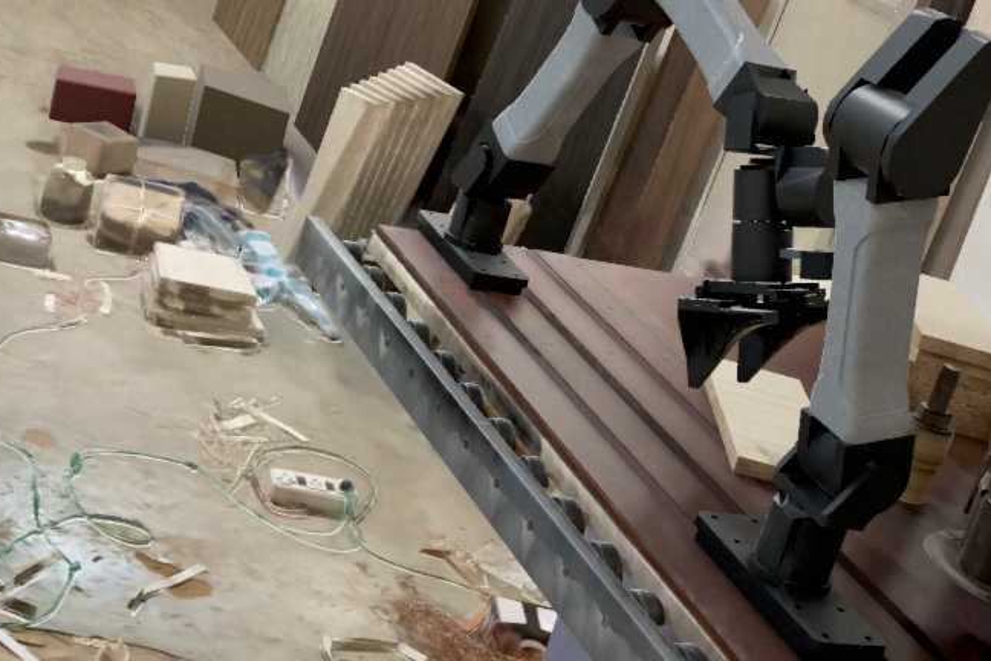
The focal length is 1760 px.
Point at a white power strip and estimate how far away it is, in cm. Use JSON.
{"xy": [274, 479], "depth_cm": 347.4}
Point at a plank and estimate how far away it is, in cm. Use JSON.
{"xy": [953, 337], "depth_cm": 191.5}
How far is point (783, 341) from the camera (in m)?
1.670
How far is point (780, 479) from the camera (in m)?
1.387
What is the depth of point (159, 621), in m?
2.923
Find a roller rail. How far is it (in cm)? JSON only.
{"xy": [415, 371], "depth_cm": 175.1}
